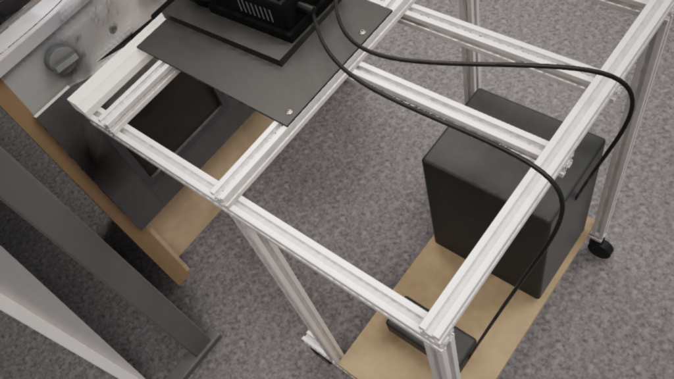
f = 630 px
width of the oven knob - 4 centimeters.
